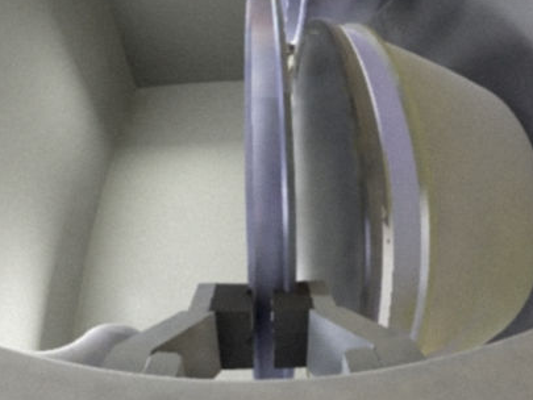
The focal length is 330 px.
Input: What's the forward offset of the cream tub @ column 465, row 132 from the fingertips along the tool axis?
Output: 1.5 in
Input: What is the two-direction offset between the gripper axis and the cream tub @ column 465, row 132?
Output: right 3.3 in, up 1.9 in
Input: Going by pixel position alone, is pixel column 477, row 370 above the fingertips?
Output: no
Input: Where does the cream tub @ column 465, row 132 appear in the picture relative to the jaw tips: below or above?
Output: above
